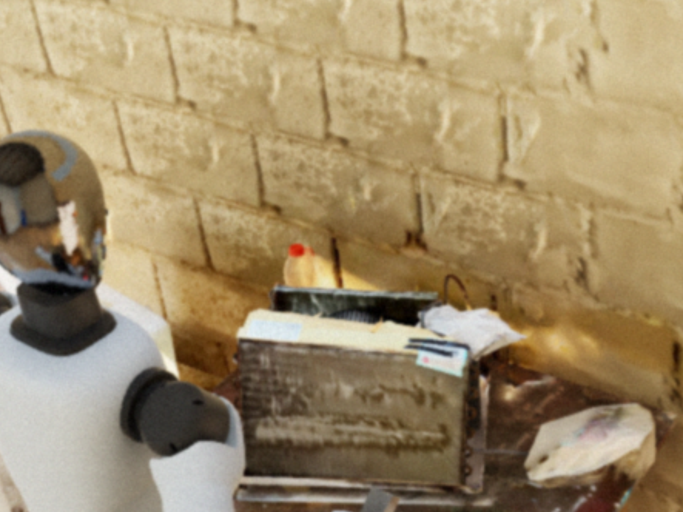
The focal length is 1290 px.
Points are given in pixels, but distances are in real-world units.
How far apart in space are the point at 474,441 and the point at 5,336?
97.0 cm

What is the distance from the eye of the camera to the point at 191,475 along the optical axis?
1637 millimetres

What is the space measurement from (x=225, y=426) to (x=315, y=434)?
60.4 cm

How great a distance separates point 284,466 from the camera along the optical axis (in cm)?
233.0

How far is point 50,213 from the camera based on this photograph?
164.3 cm

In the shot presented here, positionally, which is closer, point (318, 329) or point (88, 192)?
point (88, 192)

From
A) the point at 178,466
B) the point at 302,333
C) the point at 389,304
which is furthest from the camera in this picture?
the point at 389,304

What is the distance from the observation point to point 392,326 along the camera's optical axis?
7.391 feet

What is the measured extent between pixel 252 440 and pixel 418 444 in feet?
0.976

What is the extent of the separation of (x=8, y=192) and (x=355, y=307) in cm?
101.0

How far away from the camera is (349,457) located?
90.56 inches

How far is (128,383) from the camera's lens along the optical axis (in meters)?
1.732

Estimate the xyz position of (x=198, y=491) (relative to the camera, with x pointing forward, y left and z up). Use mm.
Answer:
(1629, 178, -294)

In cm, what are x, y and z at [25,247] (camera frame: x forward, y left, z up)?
(164.9, 39.3, 1.0)

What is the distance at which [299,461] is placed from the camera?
7.614 feet

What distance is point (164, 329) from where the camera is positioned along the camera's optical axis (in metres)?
2.849

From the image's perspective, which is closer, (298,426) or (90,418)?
(90,418)
